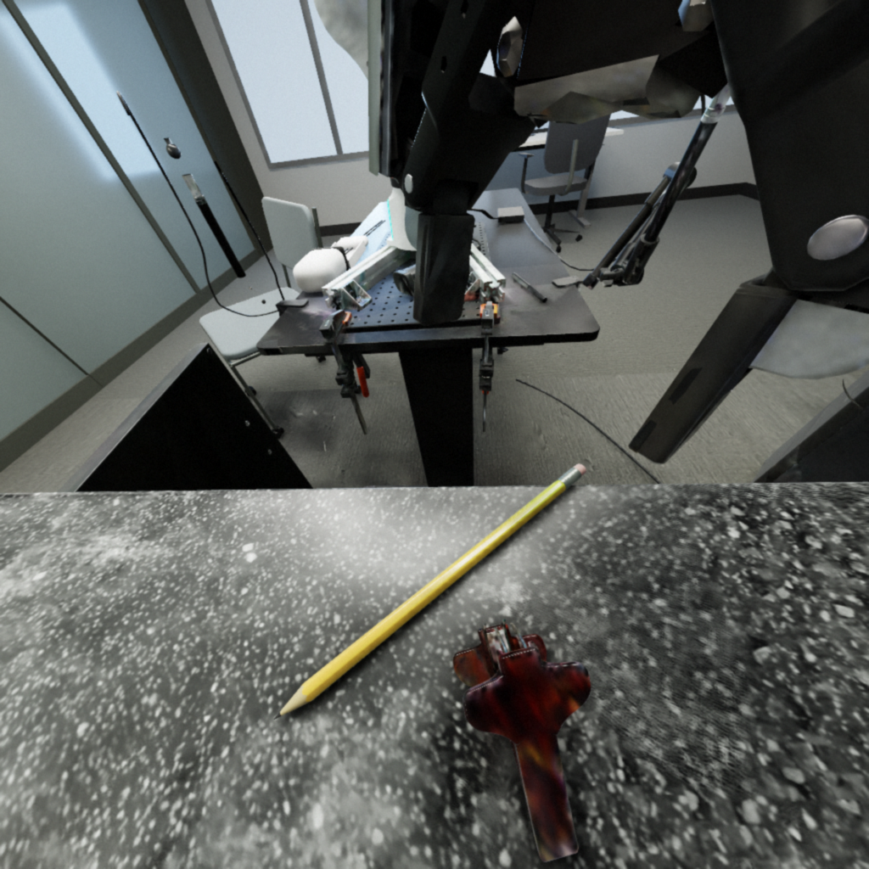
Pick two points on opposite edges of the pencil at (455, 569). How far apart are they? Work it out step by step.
Physical size ≈ 18.9 cm
Opposite edges: (274, 719), (582, 465)
Size in the image = √((582 - 274)² + (719 - 465)²) = 399 px
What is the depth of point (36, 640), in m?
0.15
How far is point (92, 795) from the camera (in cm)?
11.3
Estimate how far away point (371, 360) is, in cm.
188.6
